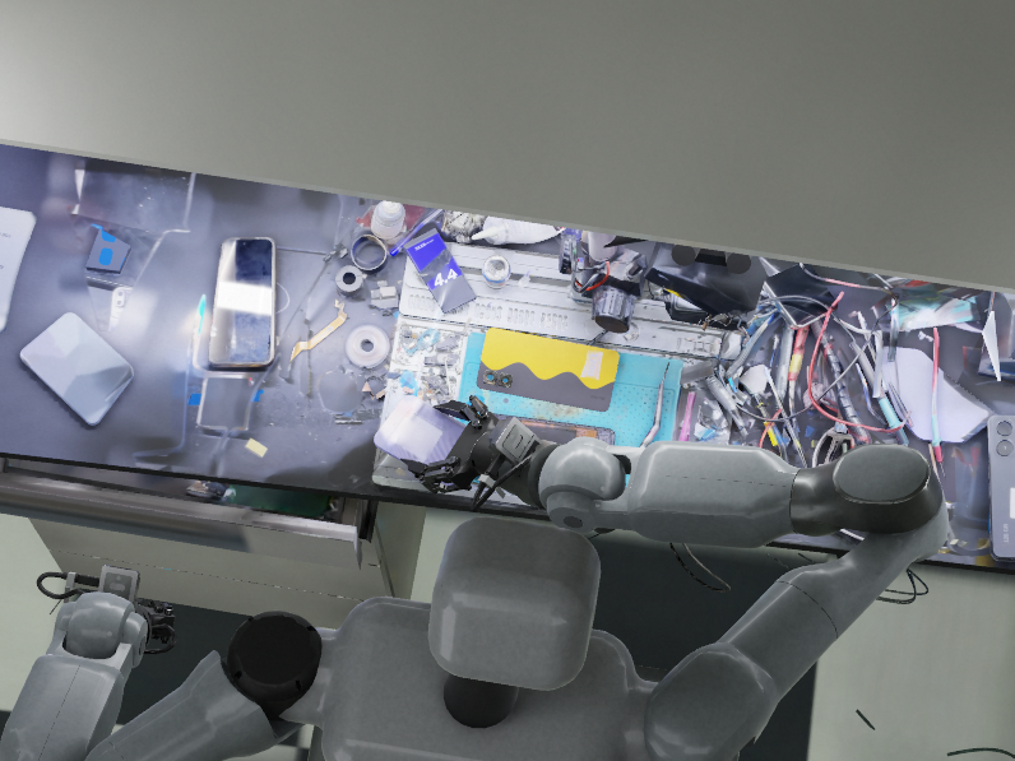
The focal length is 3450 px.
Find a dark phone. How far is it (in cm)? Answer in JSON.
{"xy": [254, 324], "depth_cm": 414.2}
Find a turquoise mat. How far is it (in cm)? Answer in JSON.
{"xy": [630, 385], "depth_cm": 409.5}
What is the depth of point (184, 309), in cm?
416.6
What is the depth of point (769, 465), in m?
3.69
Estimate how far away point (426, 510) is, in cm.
497.5
